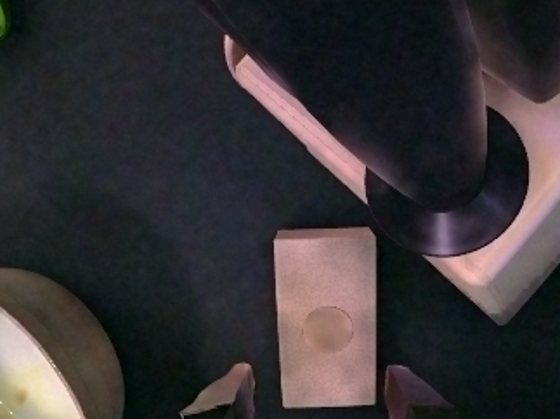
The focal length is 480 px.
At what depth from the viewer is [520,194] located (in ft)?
0.195

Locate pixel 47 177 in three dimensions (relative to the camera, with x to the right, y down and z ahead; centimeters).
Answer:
(-10.8, -1.4, 20.7)

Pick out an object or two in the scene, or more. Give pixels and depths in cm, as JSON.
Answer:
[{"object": "rectangular block", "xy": [344, 286], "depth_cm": 18.0}]

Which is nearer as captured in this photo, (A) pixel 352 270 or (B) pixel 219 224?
(A) pixel 352 270

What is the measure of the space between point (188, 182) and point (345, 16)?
18.3 cm

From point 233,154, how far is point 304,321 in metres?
0.074

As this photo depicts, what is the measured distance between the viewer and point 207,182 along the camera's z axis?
20.2cm

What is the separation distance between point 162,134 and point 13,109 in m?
0.079

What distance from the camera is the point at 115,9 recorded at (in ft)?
0.640

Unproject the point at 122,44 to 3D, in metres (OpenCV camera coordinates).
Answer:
(-0.070, -0.072, 0.197)

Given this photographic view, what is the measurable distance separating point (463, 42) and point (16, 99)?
22.5cm

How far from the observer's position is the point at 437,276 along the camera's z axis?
200mm

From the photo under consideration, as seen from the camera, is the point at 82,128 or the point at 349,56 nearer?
the point at 349,56

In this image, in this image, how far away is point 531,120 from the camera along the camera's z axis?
0.207 ft

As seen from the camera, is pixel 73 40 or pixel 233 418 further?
pixel 73 40

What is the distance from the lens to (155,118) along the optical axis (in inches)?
7.87

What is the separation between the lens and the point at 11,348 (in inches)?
8.52

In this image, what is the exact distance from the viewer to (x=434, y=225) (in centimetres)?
6.3
